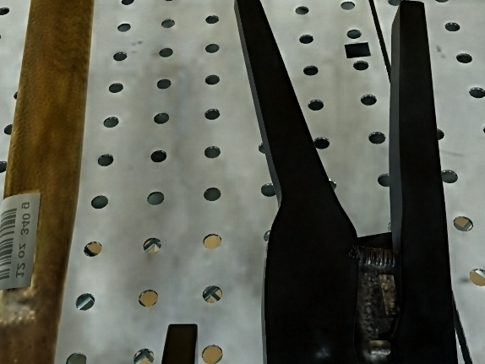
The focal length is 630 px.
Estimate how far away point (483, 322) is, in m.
0.23
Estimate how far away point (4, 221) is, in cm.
21.1
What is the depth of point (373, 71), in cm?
31.5
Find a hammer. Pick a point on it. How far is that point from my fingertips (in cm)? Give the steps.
Where the fingertips would meet: pixel (344, 343), depth ≈ 16.6 cm
Hammer: pixel (26, 245), depth ≈ 20.5 cm
Forward = object depth − fingertip depth = 20.5 − 16.6 = 3.9 cm
Right of the fingertips ≈ -9.6 cm
Down from the fingertips ≈ -2.3 cm
Straight-line distance = √(forward² + right² + down²) = √(3.9² + (-9.6)² + (-2.3)²) = 10.6 cm
